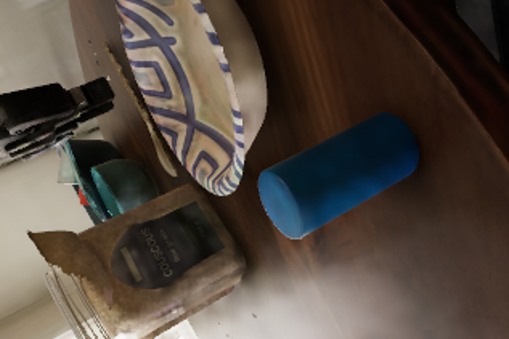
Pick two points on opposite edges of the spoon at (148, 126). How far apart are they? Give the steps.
Physical span ≈ 14.3 cm
Edges: (106, 42), (173, 176)
Span in the image = √((173 - 106)² + (176 - 42)²) = 150 px
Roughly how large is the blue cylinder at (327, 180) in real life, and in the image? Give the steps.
Physical span ≈ 6.5 cm
Edges: (266, 211), (414, 138)
Span in the image = √((414 - 266)² + (211 - 138)²) = 165 px
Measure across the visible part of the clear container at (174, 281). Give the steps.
Physical span ≈ 15.2 cm
Edges: (62, 315), (224, 225)
Span in the image = √((224 - 62)² + (315 - 225)²) = 185 px
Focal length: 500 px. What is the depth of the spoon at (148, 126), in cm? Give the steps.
Depth = focal length × physical span / span in the image = 500 × 14.3 / 150 = 47.7 cm
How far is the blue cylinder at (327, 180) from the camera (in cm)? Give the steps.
Depth = focal length × physical span / span in the image = 500 × 6.5 / 165 = 19.7 cm
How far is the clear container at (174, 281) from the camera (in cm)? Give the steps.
Depth = focal length × physical span / span in the image = 500 × 15.2 / 185 = 41.1 cm
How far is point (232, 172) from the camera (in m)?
0.278
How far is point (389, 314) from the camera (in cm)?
28.0
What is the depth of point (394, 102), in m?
0.199
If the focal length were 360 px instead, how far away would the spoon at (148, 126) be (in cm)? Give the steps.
Depth = focal length × physical span / span in the image = 360 × 14.3 / 150 = 34.3 cm
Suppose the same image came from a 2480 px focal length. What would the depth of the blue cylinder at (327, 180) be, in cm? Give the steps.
Depth = focal length × physical span / span in the image = 2480 × 6.5 / 165 = 97.7 cm
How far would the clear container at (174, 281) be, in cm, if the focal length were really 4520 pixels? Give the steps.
Depth = focal length × physical span / span in the image = 4520 × 15.2 / 185 = 371.4 cm
